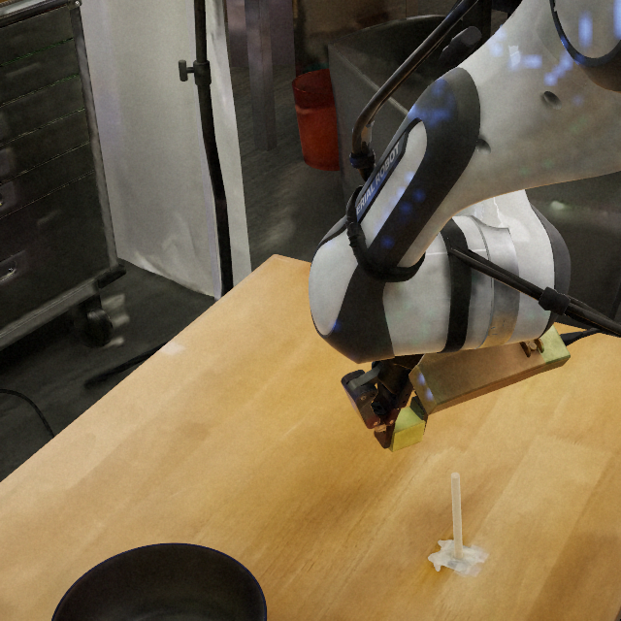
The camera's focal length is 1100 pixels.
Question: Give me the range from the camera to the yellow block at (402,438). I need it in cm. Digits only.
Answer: 102.7

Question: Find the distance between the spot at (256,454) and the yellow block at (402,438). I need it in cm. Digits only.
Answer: 18.0

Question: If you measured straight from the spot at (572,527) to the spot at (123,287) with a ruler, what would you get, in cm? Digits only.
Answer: 206.4

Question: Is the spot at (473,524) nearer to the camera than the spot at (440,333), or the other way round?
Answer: spot at (440,333)

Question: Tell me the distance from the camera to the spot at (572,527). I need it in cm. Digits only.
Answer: 102.6

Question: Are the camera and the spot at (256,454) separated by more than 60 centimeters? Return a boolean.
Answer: True

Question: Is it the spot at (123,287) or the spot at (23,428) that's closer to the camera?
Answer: spot at (23,428)

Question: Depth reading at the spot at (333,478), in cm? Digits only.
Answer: 109.8

